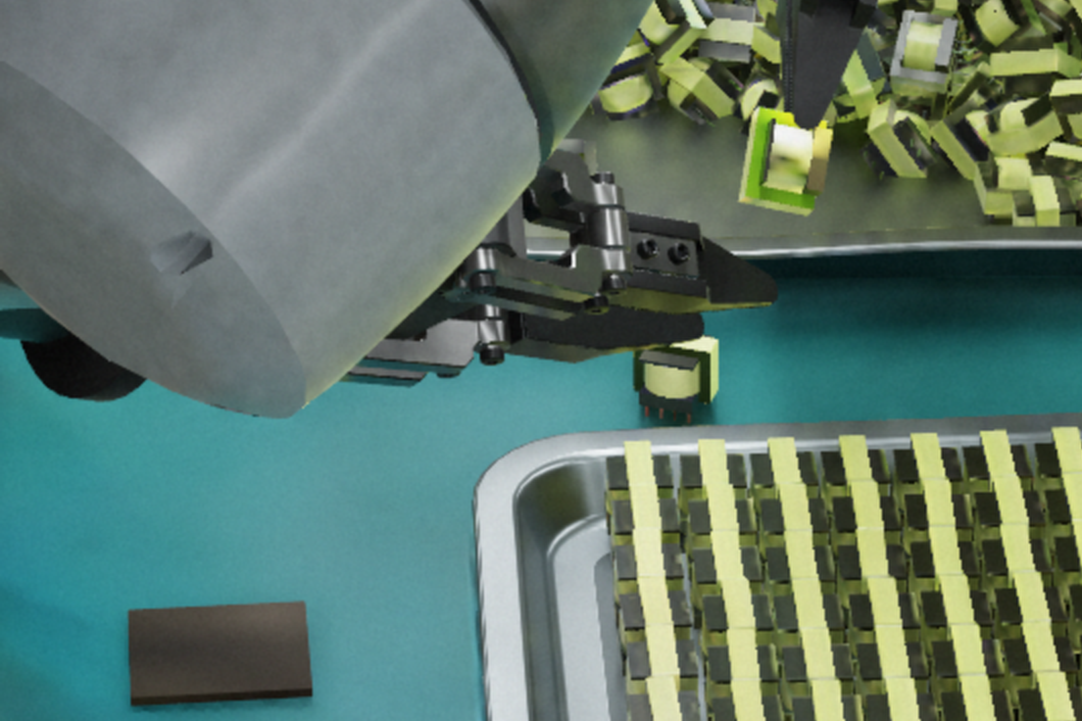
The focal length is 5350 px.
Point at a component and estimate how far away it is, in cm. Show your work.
Position in the image: (772, 166)
Edges: (778, 209), (793, 118)
Apparent size = sqrt((793 - 778)**2 + (209 - 118)**2) = 92 px
Real size ~ 2.4 cm
Distance from the camera = focal length * real size / apparent size = 5350 * 2.4 / 92 = 139.6 cm
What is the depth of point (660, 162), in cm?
173.4
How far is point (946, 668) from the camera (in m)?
1.459
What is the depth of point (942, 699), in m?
1.446
